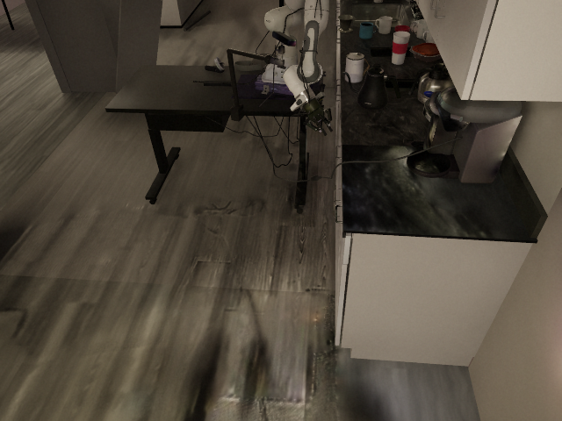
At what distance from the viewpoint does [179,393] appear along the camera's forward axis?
1.92m

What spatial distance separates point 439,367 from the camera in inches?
77.57

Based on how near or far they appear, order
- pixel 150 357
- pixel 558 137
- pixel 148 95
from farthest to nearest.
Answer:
pixel 148 95 → pixel 150 357 → pixel 558 137

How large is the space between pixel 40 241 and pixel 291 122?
6.903 ft

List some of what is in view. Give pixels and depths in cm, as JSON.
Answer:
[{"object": "grey appliance", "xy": [479, 147], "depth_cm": 149.6}, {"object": "drip plate", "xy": [420, 161], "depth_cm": 165.2}, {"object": "white cup", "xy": [397, 58], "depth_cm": 239.8}, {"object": "black kettle", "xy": [366, 96], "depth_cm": 202.6}]

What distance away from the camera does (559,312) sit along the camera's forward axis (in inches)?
48.68

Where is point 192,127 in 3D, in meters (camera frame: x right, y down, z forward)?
(-0.517, -0.486, 2.501)

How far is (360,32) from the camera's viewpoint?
106.69 inches

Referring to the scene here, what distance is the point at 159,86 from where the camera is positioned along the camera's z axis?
2.60 metres

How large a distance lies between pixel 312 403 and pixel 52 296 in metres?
1.53

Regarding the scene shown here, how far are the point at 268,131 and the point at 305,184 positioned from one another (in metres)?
0.89

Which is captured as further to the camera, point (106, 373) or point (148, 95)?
point (148, 95)

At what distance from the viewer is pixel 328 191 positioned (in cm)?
295.3

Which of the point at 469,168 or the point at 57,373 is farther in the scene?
the point at 57,373

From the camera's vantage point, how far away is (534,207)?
1.37 meters

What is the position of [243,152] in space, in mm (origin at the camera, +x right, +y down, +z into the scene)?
(-293, -458, 3353)

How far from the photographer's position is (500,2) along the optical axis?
993 mm

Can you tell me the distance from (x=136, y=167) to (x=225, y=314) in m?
1.56
